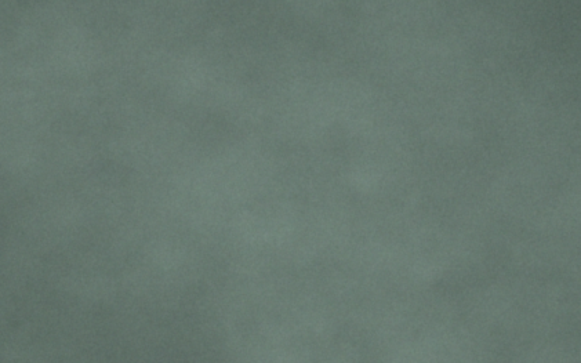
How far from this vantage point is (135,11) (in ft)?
2.550

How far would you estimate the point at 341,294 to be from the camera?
735 millimetres

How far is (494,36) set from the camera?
767mm

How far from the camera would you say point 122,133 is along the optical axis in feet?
2.494

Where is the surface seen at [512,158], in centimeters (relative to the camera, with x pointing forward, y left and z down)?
(75.0, -3.7, -0.4)

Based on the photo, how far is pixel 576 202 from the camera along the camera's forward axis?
29.26 inches

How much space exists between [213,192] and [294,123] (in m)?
0.020

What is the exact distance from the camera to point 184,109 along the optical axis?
0.762m

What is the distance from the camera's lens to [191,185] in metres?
0.752

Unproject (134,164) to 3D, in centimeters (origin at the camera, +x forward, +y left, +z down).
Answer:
(75.6, 2.6, -0.3)

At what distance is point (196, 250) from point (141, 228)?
1.1cm

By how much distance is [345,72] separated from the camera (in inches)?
30.11

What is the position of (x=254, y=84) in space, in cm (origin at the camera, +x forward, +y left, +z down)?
(76.5, 0.6, -1.7)

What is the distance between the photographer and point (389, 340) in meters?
0.729
